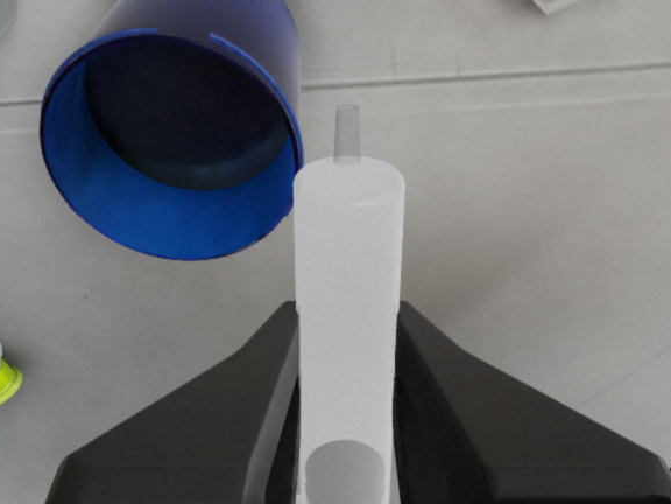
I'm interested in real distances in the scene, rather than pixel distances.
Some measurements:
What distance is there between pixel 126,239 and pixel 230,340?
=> roughly 10.4 cm
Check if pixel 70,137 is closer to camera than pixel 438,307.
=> yes
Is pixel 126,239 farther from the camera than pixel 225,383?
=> yes
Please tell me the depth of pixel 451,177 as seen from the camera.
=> roughly 25.4 cm
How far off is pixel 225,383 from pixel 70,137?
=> roughly 10.9 cm
